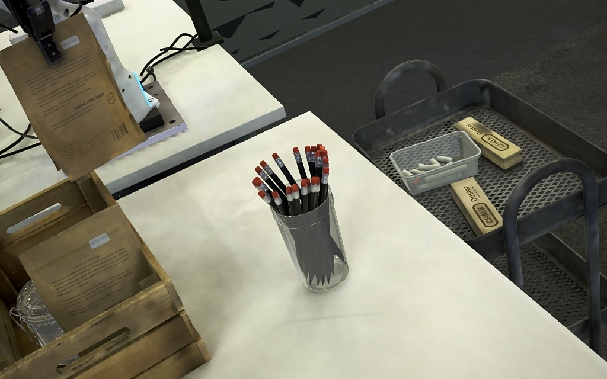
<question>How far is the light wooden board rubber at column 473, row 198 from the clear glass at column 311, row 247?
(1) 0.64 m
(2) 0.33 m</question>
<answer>(2)</answer>
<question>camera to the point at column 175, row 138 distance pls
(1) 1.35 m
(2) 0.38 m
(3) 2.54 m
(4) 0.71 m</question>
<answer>(1)</answer>
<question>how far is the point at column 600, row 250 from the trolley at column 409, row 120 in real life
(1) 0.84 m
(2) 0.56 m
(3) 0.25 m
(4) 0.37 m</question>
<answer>(1)</answer>
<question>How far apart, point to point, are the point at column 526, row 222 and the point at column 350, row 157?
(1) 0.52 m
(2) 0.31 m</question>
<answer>(2)</answer>
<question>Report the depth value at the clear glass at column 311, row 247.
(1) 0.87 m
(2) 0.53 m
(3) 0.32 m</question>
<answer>(1)</answer>
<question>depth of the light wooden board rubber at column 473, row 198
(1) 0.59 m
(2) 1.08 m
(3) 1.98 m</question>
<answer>(2)</answer>
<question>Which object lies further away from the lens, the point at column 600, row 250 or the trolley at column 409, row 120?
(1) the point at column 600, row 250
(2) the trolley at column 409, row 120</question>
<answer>(1)</answer>
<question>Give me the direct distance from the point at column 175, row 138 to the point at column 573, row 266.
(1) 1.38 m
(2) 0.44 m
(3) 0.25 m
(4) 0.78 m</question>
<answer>(4)</answer>
